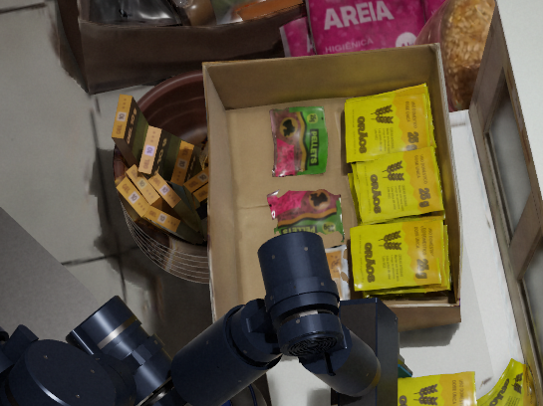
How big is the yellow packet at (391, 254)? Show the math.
Physical size ≈ 9.5 cm
Edges: (351, 258), (430, 251)
Size in pixels = sqrt((430 - 351)^2 + (258 - 251)^2) = 79 px
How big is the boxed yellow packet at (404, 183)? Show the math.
Physical size ≈ 10.1 cm
Edges: (359, 191), (438, 178)
Size in pixels = sqrt((438 - 359)^2 + (191 - 178)^2) = 80 px
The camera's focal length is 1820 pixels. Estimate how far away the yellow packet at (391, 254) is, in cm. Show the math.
Depth = focal length * physical size / size in pixels = 1820 * 9.5 / 79 = 218.9 cm
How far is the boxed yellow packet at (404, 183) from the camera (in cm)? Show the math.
Depth = focal length * physical size / size in pixels = 1820 * 10.1 / 80 = 229.8 cm
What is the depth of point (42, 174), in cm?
298.9
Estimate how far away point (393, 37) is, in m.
2.644
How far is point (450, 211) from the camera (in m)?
2.143
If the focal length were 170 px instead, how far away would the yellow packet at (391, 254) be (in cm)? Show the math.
Depth = focal length * physical size / size in pixels = 170 * 9.5 / 79 = 20.4 cm
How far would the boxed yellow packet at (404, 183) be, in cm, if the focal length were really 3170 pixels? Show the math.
Depth = focal length * physical size / size in pixels = 3170 * 10.1 / 80 = 400.2 cm
